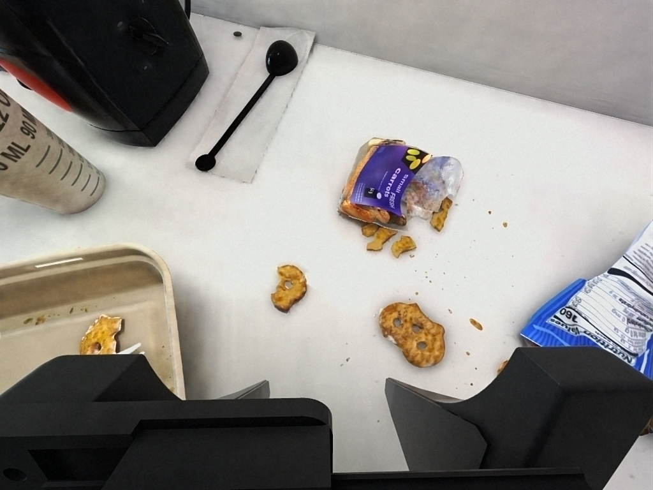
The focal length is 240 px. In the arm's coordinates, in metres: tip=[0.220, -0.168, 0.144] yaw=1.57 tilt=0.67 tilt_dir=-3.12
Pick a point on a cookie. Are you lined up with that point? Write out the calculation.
Cookie: at (417, 357)
Going straight down, the gripper lands at: (327, 367)
Gap right in the picture ~ 0.076 m
Gap up in the picture ~ 0.007 m
Picture right, in the arm's axes = (cos(yaw), sin(yaw)) = (cos(1.57), sin(1.57)) = (0.001, 1.000)
Picture up, in the arm's axes = (-sin(yaw), cos(yaw)) = (-1.000, 0.001)
Move = gap right * picture right + gap up * picture up = 0.076 * (0.001, 1.000) + 0.007 * (-1.000, 0.001) = (-0.007, 0.076) m
Target = tip + move = (0.220, -0.168) + (-0.007, 0.076) = (0.213, -0.092) m
Distance to move = sqrt((-0.007)**2 + 0.076**2) = 0.076 m
Lined up (within 0.02 m)? 0.076 >= 0.02, so no
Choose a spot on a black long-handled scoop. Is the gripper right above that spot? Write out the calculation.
Black long-handled scoop: at (277, 60)
Going straight down, the gripper lands at: (327, 367)
Gap right in the picture ~ -0.057 m
Gap up in the picture ~ 0.348 m
Picture right, in the arm's axes = (cos(yaw), sin(yaw)) = (cos(1.57), sin(1.57)) = (0.001, 1.000)
Picture up, in the arm's axes = (-sin(yaw), cos(yaw)) = (-1.000, 0.001)
Move = gap right * picture right + gap up * picture up = -0.057 * (0.001, 1.000) + 0.348 * (-1.000, 0.001) = (-0.348, -0.057) m
Target = tip + move = (0.220, -0.168) + (-0.348, -0.057) = (-0.128, -0.225) m
Distance to move = sqrt((-0.348)**2 + (-0.057)**2) = 0.353 m
Lined up (within 0.02 m)? 0.353 >= 0.02, so no
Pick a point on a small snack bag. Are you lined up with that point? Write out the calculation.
Small snack bag: at (389, 184)
Going straight down, the gripper lands at: (327, 367)
Gap right in the picture ~ 0.057 m
Gap up in the picture ~ 0.152 m
Picture right, in the arm's axes = (cos(yaw), sin(yaw)) = (cos(1.57), sin(1.57)) = (0.001, 1.000)
Picture up, in the arm's axes = (-sin(yaw), cos(yaw)) = (-1.000, 0.001)
Move = gap right * picture right + gap up * picture up = 0.057 * (0.001, 1.000) + 0.152 * (-1.000, 0.001) = (-0.152, 0.057) m
Target = tip + move = (0.220, -0.168) + (-0.152, 0.057) = (0.068, -0.111) m
Distance to move = sqrt((-0.152)**2 + 0.057**2) = 0.162 m
Lined up (within 0.02 m)? 0.162 >= 0.02, so no
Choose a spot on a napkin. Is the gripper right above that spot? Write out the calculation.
Napkin: at (242, 145)
Going straight down, the gripper lands at: (327, 367)
Gap right in the picture ~ -0.096 m
Gap up in the picture ~ 0.233 m
Picture right, in the arm's axes = (cos(yaw), sin(yaw)) = (cos(1.57), sin(1.57)) = (0.001, 1.000)
Picture up, in the arm's axes = (-sin(yaw), cos(yaw)) = (-1.000, 0.001)
Move = gap right * picture right + gap up * picture up = -0.096 * (0.001, 1.000) + 0.233 * (-1.000, 0.001) = (-0.233, -0.096) m
Target = tip + move = (0.220, -0.168) + (-0.233, -0.096) = (-0.013, -0.264) m
Distance to move = sqrt((-0.233)**2 + (-0.096)**2) = 0.252 m
Lined up (within 0.02 m)? 0.252 >= 0.02, so no
